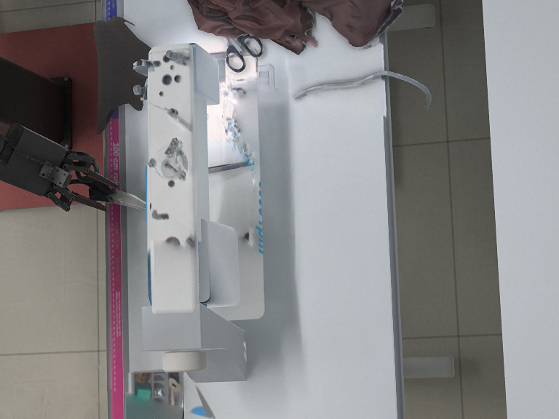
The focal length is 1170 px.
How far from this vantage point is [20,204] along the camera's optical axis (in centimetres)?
301.8

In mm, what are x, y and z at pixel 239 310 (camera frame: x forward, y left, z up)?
(2058, 70, -177)

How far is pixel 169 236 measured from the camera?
1.874 meters

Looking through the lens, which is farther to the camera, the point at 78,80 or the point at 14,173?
the point at 78,80

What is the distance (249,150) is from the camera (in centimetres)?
208.9

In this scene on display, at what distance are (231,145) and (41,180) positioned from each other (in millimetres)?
346

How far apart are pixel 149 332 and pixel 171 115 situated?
351 mm

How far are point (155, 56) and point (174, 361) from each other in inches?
19.60

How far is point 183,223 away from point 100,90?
431 mm

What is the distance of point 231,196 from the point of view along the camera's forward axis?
208.9 centimetres

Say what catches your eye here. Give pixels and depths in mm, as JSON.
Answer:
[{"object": "dark handled scissors", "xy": [235, 46], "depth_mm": 2113}, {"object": "steel tweezers", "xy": [211, 169], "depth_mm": 2095}, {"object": "grey curved rod", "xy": [295, 97], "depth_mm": 2069}]

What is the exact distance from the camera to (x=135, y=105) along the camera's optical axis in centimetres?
213.6

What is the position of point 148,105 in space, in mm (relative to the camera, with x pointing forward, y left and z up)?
(1911, 213, 169)

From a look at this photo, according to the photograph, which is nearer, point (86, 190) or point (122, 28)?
point (122, 28)

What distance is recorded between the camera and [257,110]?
6.870ft

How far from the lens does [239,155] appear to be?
2.093 meters

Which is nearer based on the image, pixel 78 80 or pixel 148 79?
pixel 148 79

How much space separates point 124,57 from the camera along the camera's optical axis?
2.160 metres
